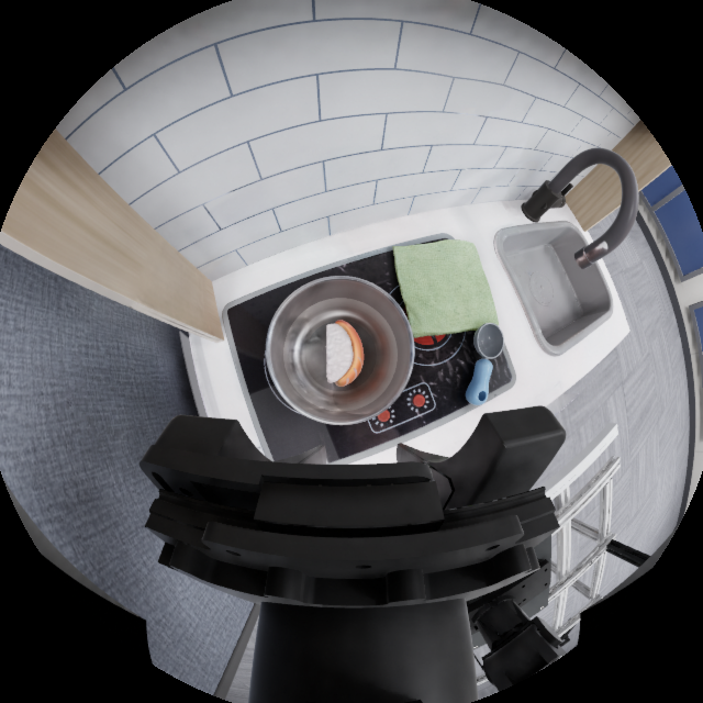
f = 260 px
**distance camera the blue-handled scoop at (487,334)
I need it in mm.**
245 millimetres

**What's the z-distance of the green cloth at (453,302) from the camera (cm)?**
24.5 centimetres

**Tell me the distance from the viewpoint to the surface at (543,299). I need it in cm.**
33.6 centimetres

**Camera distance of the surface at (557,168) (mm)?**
213 millimetres

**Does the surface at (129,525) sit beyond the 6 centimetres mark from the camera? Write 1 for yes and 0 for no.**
1

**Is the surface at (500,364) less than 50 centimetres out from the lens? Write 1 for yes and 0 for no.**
1

